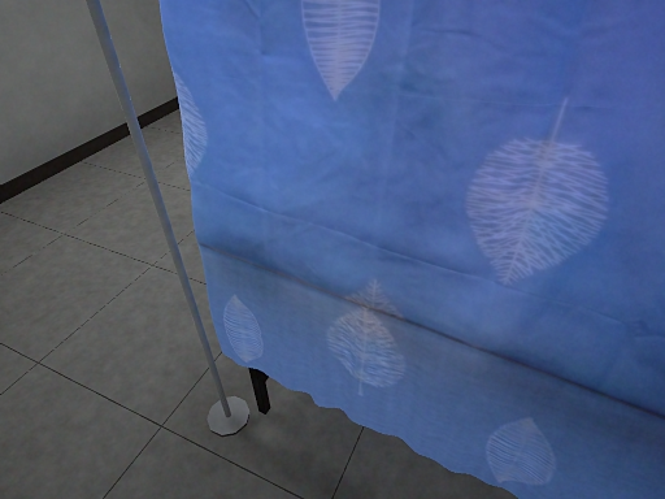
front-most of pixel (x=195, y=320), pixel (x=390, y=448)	pixel (x=195, y=320)
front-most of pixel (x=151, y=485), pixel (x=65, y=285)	pixel (x=151, y=485)
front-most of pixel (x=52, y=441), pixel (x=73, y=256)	pixel (x=52, y=441)
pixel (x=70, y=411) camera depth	146 centimetres
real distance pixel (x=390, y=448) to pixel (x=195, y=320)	72 centimetres
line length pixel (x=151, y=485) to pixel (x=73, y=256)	128 centimetres
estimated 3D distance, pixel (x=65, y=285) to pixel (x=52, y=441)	78 centimetres
